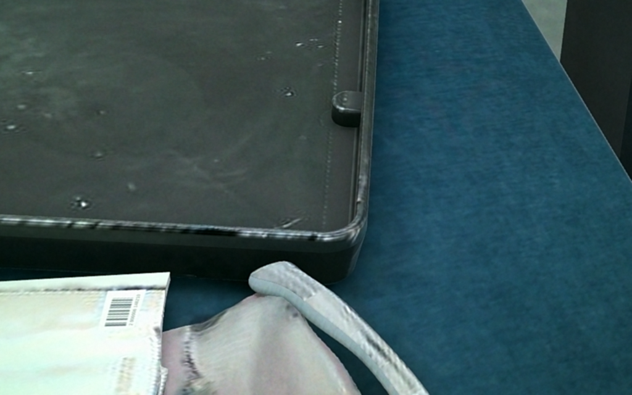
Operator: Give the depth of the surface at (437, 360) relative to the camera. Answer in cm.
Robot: 103 cm
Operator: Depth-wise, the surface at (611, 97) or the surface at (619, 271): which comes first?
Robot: the surface at (619, 271)
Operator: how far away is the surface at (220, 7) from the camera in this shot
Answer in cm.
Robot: 126 cm
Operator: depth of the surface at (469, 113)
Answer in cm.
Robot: 119 cm
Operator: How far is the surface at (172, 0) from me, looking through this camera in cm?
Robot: 126 cm
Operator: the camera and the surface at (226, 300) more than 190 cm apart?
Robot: no
